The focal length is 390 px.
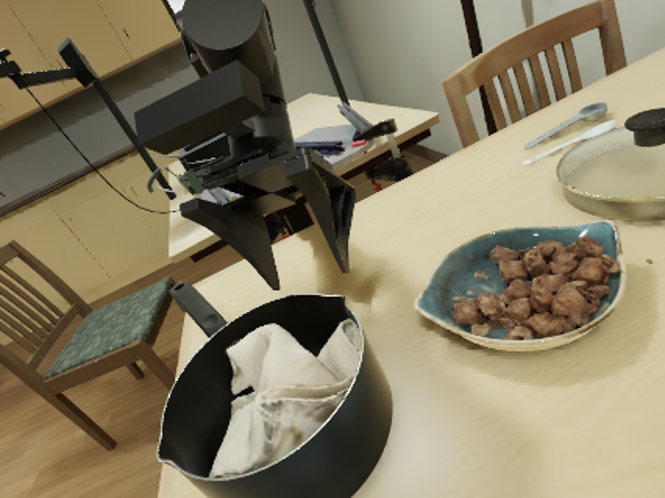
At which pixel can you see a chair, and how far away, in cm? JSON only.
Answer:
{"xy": [94, 341], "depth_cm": 152.3}

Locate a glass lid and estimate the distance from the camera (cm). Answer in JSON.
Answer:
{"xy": [656, 181], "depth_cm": 44.1}

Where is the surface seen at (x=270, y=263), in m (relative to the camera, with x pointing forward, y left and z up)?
(0.386, 0.061, -0.014)

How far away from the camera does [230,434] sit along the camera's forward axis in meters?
0.380

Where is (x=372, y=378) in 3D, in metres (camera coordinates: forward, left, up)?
(0.335, -0.034, -0.110)

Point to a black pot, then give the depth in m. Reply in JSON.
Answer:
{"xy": [194, 450], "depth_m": 0.380}

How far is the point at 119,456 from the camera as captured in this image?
1.592 meters

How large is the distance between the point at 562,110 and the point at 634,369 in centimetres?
62.7

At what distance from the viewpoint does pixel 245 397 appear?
456 mm

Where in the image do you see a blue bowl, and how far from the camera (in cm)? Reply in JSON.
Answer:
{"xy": [462, 281], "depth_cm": 47.6}

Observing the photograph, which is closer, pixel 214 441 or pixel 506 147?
pixel 214 441

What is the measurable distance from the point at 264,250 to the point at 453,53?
1.944 meters

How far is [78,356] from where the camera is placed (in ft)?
4.809

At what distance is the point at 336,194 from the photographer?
0.348 m

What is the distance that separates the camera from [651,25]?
1051 mm

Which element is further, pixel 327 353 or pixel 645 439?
pixel 327 353

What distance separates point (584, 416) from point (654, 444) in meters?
0.043

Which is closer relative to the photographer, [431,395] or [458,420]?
[458,420]

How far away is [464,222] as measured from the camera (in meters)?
0.596

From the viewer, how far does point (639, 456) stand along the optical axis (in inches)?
10.86

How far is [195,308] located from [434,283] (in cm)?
30.5
